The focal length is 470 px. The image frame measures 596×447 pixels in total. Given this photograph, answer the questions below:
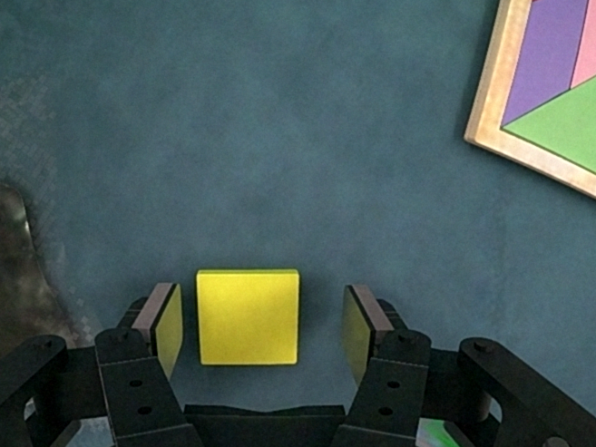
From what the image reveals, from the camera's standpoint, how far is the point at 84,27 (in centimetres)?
14.1

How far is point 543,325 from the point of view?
184 mm

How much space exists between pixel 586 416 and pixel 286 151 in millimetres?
119

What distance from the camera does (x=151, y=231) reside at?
0.520ft

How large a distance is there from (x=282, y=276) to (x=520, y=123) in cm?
10.1

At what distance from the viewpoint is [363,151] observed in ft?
0.53

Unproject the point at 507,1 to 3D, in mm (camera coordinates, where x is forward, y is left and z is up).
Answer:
(147, -76, 81)

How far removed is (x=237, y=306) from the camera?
16.2 centimetres

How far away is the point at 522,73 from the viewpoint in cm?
15.1

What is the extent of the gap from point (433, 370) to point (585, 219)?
11.9 centimetres

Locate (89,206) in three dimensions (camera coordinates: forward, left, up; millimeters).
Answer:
(154, 73, 7)

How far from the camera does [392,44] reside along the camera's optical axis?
15.3cm

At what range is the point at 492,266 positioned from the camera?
175 millimetres

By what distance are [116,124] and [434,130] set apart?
0.11 metres

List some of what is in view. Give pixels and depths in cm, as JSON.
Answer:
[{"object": "wooden tangram board", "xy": [512, 14], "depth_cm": 14.6}]
